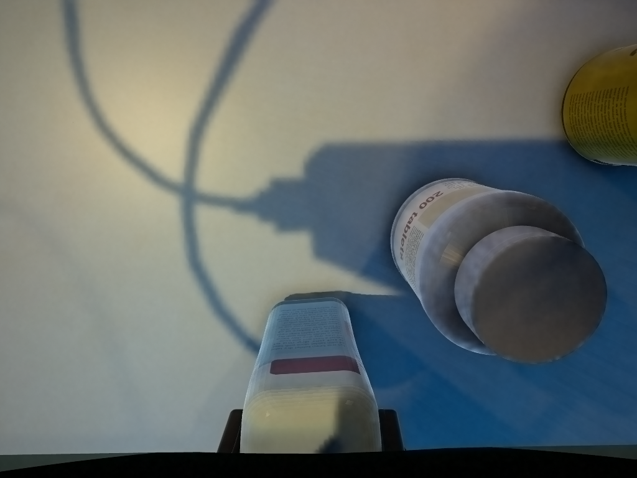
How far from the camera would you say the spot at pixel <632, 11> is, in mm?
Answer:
It's 227 mm away.
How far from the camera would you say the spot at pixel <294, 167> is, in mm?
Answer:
It's 236 mm away.
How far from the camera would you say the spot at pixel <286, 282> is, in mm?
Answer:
It's 247 mm away.
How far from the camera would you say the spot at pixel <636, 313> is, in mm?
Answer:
It's 255 mm away.
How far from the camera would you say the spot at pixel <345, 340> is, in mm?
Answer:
It's 188 mm away.
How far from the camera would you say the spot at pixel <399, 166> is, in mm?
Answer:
It's 237 mm away.
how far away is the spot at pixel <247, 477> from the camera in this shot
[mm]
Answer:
17 mm or so.
